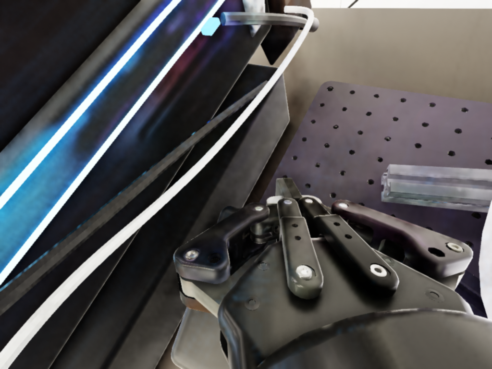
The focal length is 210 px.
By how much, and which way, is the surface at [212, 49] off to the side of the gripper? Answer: 2.2 inches to the left
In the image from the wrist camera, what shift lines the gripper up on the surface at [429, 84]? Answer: 6.9 inches to the right, 3.1 inches up
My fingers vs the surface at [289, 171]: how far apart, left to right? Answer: 0.7 inches to the right
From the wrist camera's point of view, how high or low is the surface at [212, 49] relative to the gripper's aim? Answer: 4.0 inches up
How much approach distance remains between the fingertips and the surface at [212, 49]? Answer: roughly 1.5 inches
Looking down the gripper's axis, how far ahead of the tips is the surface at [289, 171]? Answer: roughly 2.2 inches
